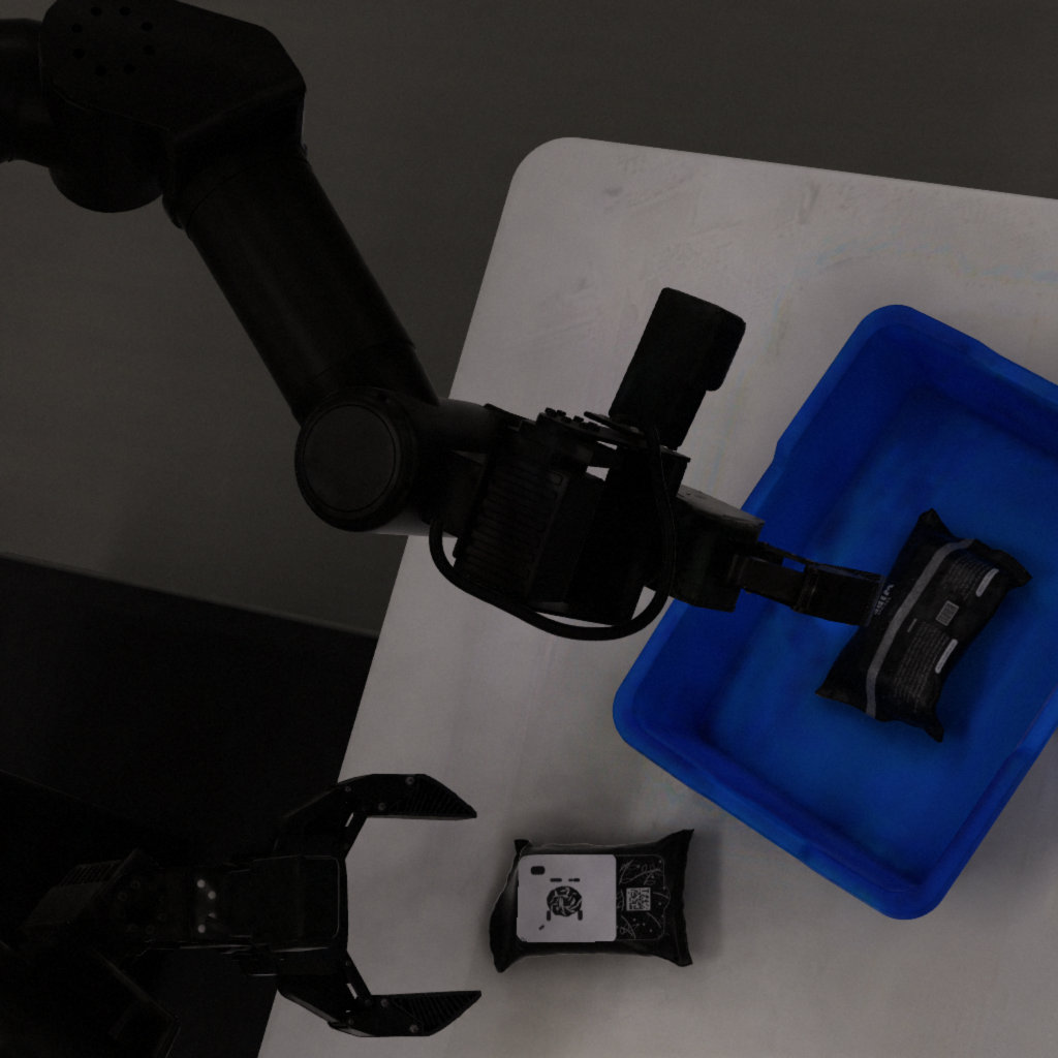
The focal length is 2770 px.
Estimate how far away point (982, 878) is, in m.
1.659
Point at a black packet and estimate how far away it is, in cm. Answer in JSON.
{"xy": [636, 893], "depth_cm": 170.8}
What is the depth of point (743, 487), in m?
1.786
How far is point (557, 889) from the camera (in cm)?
171.5
